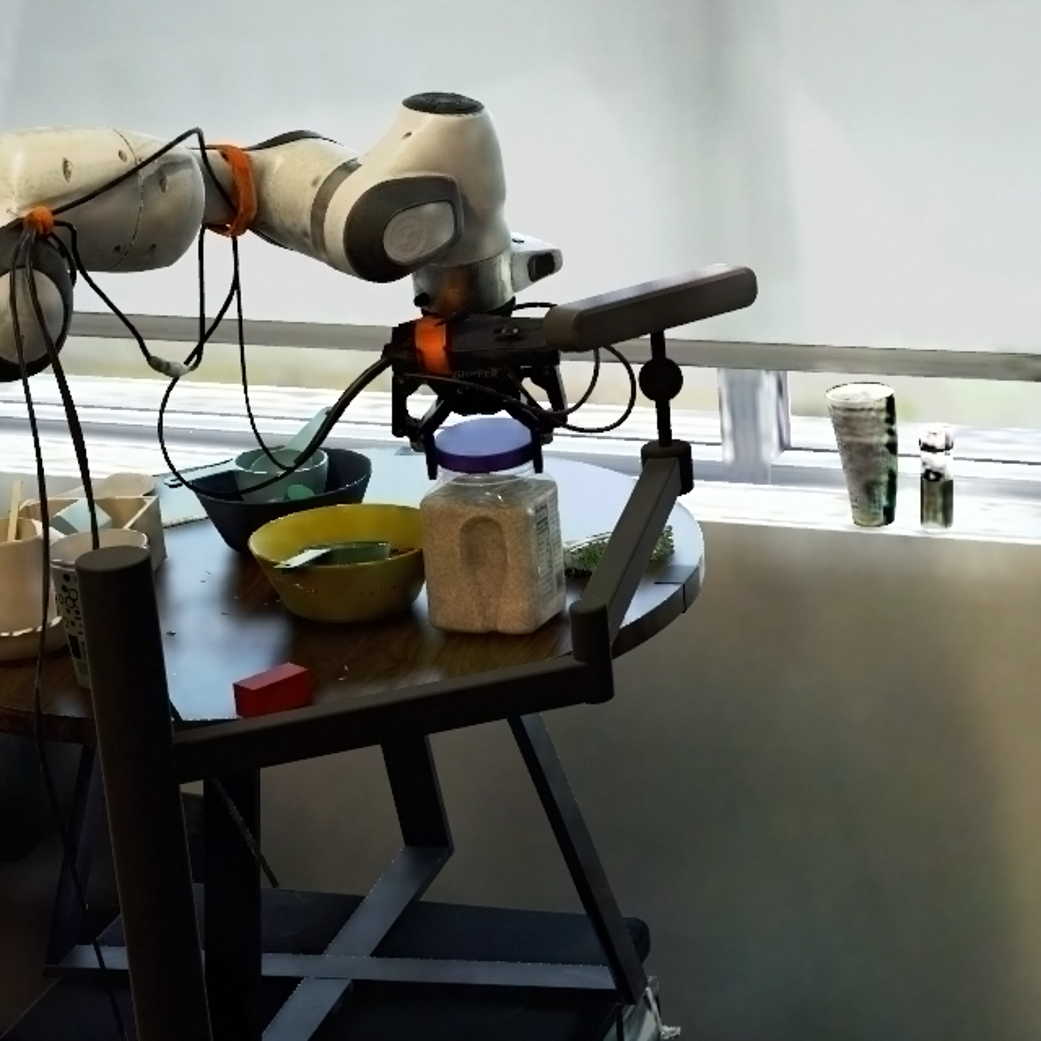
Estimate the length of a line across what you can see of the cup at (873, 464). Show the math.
Real size ~ 16.2 cm
Edge pixels: (857, 382), (886, 525)
Apparent size = sqrt((886 - 857)**2 + (525 - 382)**2) = 146 px
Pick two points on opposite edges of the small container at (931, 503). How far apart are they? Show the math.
Real size ~ 12.0 cm
Edge pixels: (936, 422), (936, 531)
Apparent size = 531 - 422 = 109 px
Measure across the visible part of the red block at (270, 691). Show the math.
Real size ~ 6.6 cm
Edge pixels: (236, 703), (310, 679)
Apparent size = sqrt((310 - 236)**2 + (703 - 679)**2) = 78 px
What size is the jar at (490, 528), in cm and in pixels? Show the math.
Real size ~ 14.1 cm
Edge pixels: (487, 473), (498, 630)
Apparent size = sqrt((498 - 487)**2 + (630 - 473)**2) = 157 px
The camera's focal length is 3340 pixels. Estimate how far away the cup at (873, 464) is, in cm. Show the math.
Distance from the camera = focal length * real size / apparent size = 3340 * 16.2 / 146 = 370.6 cm
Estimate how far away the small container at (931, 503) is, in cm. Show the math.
Distance from the camera = focal length * real size / apparent size = 3340 * 12.0 / 109 = 367.7 cm
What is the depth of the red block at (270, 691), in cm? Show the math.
Distance from the camera = focal length * real size / apparent size = 3340 * 6.6 / 78 = 282.6 cm
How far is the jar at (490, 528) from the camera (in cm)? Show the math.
Distance from the camera = focal length * real size / apparent size = 3340 * 14.1 / 157 = 300.0 cm
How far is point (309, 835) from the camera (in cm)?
415.1
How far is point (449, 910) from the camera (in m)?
3.394
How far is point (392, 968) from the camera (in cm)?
324.9
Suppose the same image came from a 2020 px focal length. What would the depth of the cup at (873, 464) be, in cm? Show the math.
Distance from the camera = focal length * real size / apparent size = 2020 * 16.2 / 146 = 224.1 cm
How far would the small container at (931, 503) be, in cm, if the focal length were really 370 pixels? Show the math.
Distance from the camera = focal length * real size / apparent size = 370 * 12.0 / 109 = 40.7 cm
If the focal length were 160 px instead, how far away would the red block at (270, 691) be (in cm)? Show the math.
Distance from the camera = focal length * real size / apparent size = 160 * 6.6 / 78 = 13.5 cm
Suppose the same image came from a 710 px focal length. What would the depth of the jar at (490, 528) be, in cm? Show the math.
Distance from the camera = focal length * real size / apparent size = 710 * 14.1 / 157 = 63.8 cm
